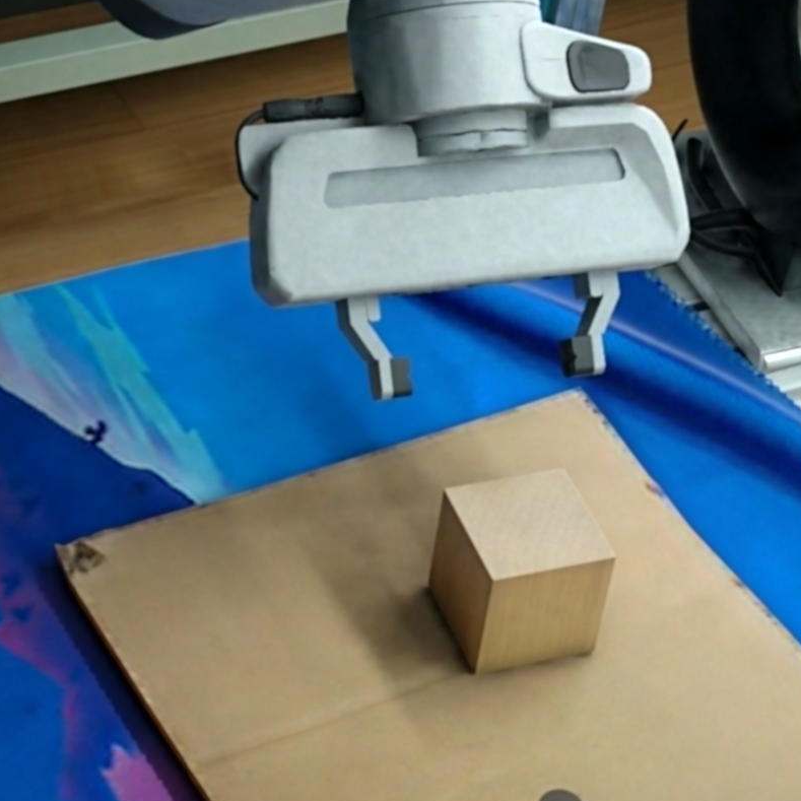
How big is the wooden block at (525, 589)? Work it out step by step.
Physical size ≈ 8.3 cm
Opposite edges: (503, 478), (540, 660)
Apparent size = √((540 − 503)² + (660 − 478)²) = 186 px
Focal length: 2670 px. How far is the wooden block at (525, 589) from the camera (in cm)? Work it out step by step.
Depth = focal length × physical size ÷ apparent size = 2670 × 8.3 ÷ 186 = 119.1 cm
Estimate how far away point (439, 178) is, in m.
1.187
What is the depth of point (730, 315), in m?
1.412
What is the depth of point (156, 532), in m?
1.225
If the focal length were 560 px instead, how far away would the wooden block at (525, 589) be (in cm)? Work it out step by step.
Depth = focal length × physical size ÷ apparent size = 560 × 8.3 ÷ 186 = 25.0 cm
